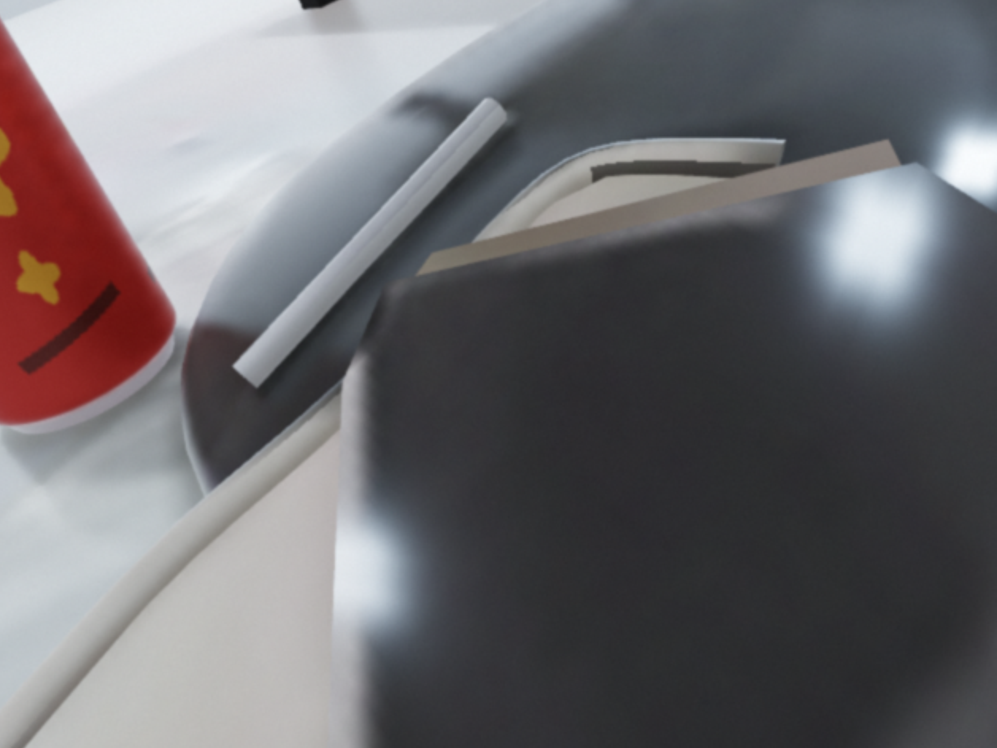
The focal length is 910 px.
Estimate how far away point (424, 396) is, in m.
0.096
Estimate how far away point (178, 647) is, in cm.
11.2
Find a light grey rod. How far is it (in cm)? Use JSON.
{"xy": [337, 278], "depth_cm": 18.6}
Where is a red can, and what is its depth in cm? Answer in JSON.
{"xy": [2, 196], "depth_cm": 20.6}
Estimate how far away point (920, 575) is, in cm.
6.8
